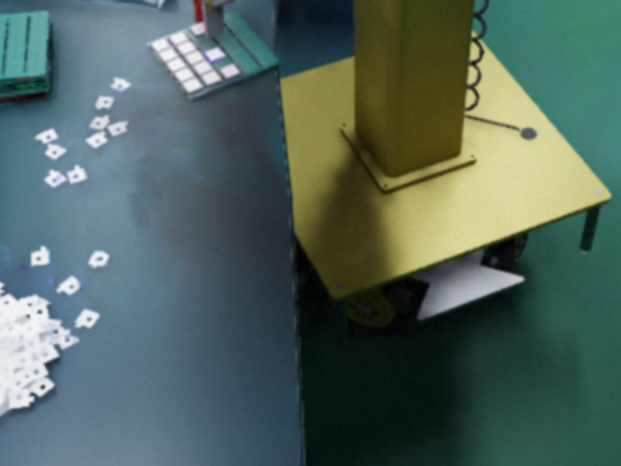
estimated 3D distance, the point at (601, 307) to the green board at (38, 31) (feet):
4
the green board at (38, 31) depth (from camera) (feet):
5
measured distance the point at (603, 41) to the point at (413, 301) (feet):
3
the point at (413, 301) depth (feet):
6
